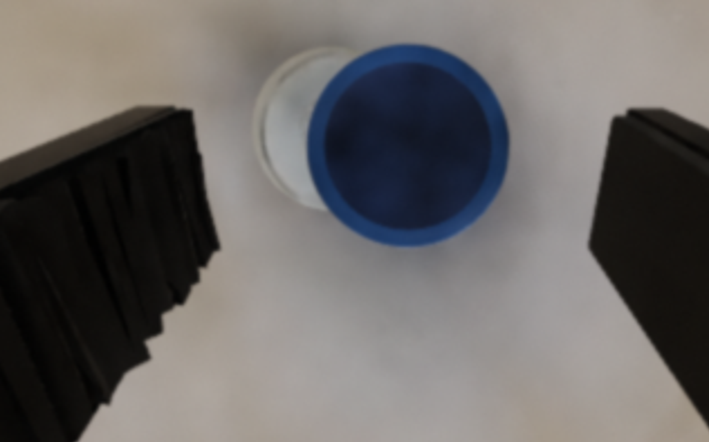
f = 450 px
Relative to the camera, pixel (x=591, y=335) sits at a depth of 0.169 m.
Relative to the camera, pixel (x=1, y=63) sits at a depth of 0.174 m.
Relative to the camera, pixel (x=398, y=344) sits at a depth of 0.183 m.
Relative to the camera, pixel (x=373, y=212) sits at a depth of 0.103 m.
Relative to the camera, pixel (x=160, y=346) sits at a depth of 0.188 m.
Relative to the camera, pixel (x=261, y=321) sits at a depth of 0.188 m.
